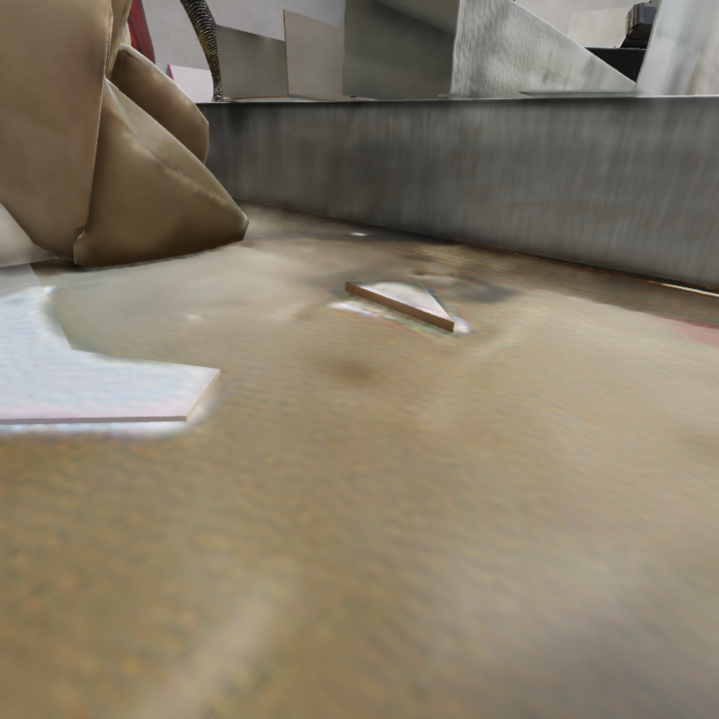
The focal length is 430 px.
- depth from camera for the white triangular chip @ (412, 305)
Measure in inches. Digits only.
= 4.0
- Can you measure point (355, 33) to point (197, 164) (inches)? Digits only.
= 3.8
- Is point (172, 138) set back farther from the camera than the white sheet @ (97, 383)? True or false?
= True
- Tell me the distance from the viewpoint to point (10, 112). Measure in inches. Digits only.
= 4.0
- Tell me the distance between the camera and point (197, 164). Measure in inches. Digits only.
= 5.5
- What depth does the camera see point (244, 219) at (inches)? Digits only.
= 6.1
- Judging from the image, how far is the white sheet @ (97, 383) from the white triangular chip @ (412, 305) (inches)? Digits only.
= 2.5
